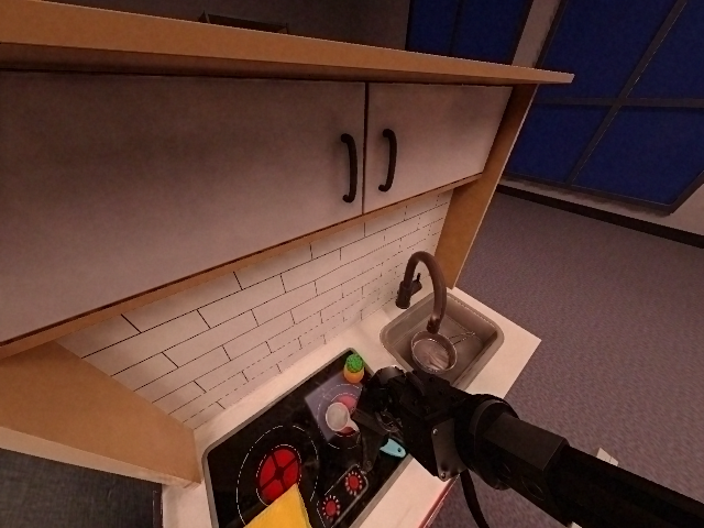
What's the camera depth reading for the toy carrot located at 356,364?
Maybe 36.3 cm.
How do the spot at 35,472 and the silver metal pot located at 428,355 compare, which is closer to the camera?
I'd say the spot at 35,472.
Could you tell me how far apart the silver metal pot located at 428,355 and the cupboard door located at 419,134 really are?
Best guess: 44.5 cm.
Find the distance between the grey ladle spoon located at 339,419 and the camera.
Roughly 33.8 cm from the viewpoint.
